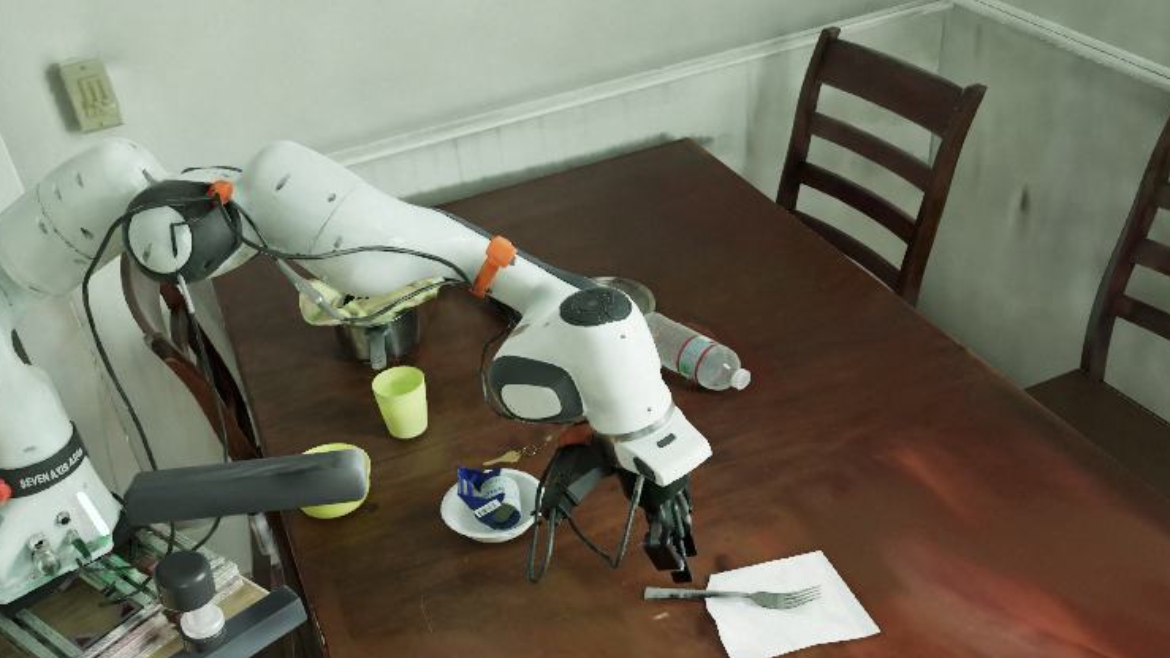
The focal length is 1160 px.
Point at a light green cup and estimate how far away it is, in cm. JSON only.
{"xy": [407, 397], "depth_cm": 163.5}
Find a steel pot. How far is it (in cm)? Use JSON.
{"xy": [383, 339], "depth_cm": 176.8}
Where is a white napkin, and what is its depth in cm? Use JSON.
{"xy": [736, 625], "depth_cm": 131.9}
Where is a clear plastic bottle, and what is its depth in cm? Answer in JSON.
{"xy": [687, 344], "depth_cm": 166.9}
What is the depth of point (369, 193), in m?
1.178
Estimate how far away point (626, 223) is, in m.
2.100
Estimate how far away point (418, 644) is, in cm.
137.5
